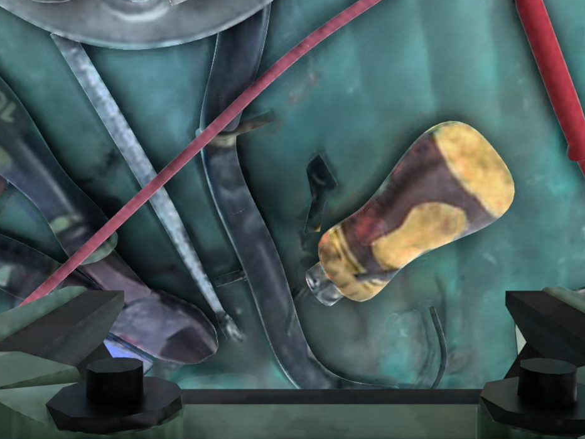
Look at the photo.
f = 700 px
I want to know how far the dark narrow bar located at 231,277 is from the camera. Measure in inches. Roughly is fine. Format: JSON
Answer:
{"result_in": 9}
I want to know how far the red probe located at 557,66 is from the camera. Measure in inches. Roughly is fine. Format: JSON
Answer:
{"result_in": 8}
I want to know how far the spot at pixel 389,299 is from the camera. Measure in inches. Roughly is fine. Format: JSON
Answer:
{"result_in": 10}
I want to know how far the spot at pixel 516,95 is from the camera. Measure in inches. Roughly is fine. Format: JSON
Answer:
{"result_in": 9}
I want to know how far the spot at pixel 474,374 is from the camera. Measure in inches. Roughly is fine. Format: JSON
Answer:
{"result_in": 11}
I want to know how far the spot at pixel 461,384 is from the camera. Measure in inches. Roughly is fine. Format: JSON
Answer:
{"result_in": 11}
